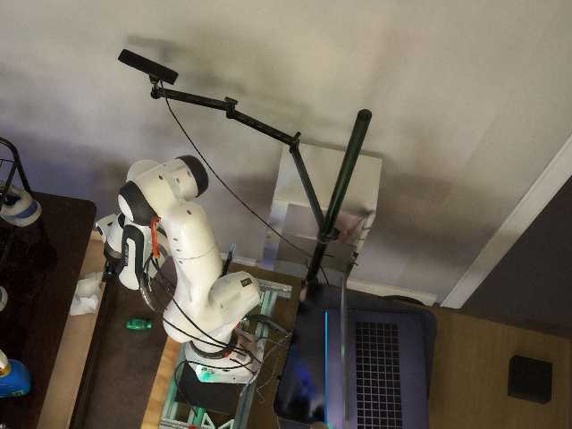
- Verify: the black metal shoe rack at (16, 157) has smaller depth from the camera than the point at (514, 230). (Y/N)
- Y.
- Verify: the point at (344, 353) has smaller depth from the camera than the point at (19, 306). (Y/N)
- Y.
- Verify: the point at (552, 37) has smaller depth from the camera than the point at (22, 348). (Y/N)
- Y.
